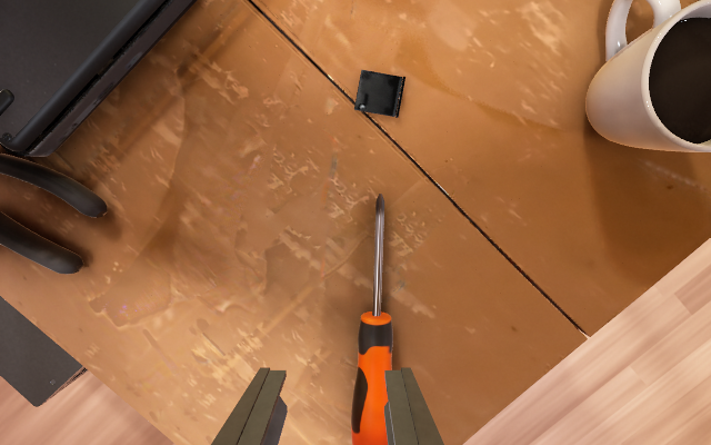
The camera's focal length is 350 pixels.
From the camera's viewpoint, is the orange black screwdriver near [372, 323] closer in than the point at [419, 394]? no
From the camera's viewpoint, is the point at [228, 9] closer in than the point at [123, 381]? yes
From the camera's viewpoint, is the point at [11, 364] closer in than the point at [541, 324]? no
